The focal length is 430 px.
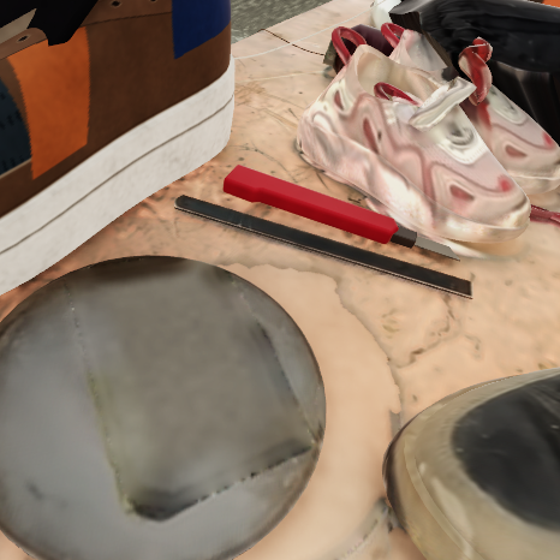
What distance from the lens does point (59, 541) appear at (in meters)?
0.12

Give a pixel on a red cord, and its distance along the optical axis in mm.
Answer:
(536, 213), 306 mm

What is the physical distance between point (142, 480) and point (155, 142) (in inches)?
6.57

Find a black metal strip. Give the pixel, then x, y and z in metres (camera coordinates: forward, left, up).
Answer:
(370, 261), at (0.243, -0.049, 0.009)

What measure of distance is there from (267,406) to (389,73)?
237 mm

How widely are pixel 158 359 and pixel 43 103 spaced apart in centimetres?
10.7

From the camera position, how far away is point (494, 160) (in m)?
0.27

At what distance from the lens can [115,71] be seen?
7.39 inches

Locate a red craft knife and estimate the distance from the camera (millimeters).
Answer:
[308, 204], 254 millimeters

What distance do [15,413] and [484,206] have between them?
0.25 metres

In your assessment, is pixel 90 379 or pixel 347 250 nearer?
pixel 90 379

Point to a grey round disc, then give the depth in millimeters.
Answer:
(126, 478), 133 millimeters

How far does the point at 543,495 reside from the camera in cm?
11.8

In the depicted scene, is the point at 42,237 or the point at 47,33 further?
the point at 42,237

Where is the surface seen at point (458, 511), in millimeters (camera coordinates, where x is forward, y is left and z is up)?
(122, -51, -67)

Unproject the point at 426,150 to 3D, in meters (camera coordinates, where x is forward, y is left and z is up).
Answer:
(0.257, -0.081, 0.071)

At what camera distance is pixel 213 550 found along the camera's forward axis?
0.12 metres

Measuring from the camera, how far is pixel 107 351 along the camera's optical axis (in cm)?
16.3

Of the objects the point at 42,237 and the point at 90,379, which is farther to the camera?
the point at 42,237

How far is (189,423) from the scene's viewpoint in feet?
0.49

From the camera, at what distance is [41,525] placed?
0.12 meters
